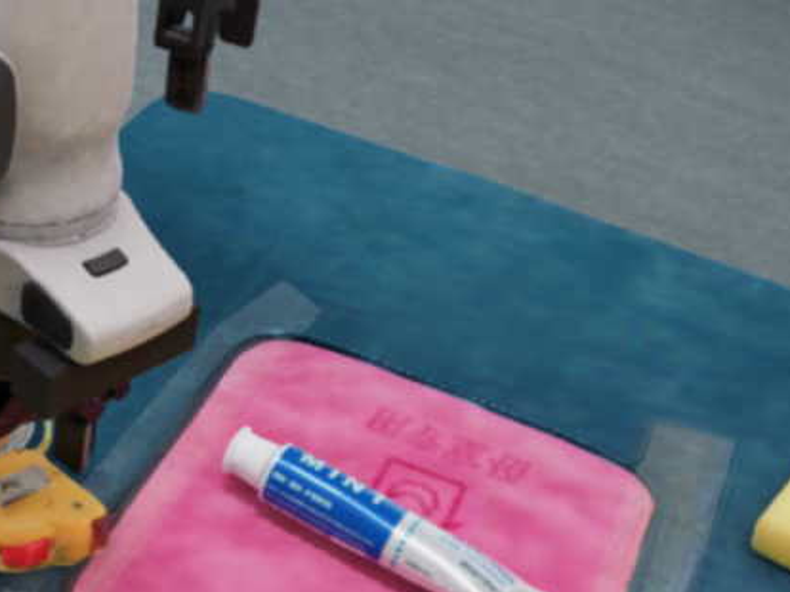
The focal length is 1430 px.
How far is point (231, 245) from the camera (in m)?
1.039
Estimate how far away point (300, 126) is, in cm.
118.1
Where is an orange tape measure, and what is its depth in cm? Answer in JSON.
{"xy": [14, 493], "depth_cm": 76.5}
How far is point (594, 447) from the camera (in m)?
0.917
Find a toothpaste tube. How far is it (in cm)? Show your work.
Pixel: (409, 535)
Opposite edges: (386, 567), (416, 514)
Size in pixels = √((416 - 386)² + (567 - 514)²) = 61 px
Physical size ≈ 3.5 cm
Depth = focal length · physical size / size in pixels = 1430 · 3.5 / 61 = 82.0 cm
